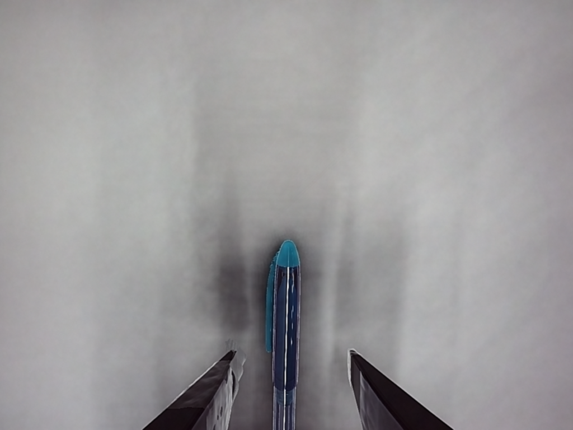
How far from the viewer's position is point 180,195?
3.69 inches

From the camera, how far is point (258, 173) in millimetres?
94

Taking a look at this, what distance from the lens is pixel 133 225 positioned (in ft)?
0.309

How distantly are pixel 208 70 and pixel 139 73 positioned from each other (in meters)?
0.032

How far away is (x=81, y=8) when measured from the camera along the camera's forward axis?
0.088 m

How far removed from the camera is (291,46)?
91 millimetres

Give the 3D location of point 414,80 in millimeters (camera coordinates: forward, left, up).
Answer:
(93, -60, 63)

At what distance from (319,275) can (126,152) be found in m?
0.109

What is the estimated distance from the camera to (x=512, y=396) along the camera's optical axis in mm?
103

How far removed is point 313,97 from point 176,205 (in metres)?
0.082

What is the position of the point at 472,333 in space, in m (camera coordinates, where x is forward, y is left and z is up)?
(0.101, -0.095, -0.061)

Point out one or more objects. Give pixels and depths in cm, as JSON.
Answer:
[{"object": "pen cap", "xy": [285, 286], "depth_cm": 8.4}]

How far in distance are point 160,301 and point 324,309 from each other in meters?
0.081

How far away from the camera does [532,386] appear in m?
0.103

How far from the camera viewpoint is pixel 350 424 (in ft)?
0.337
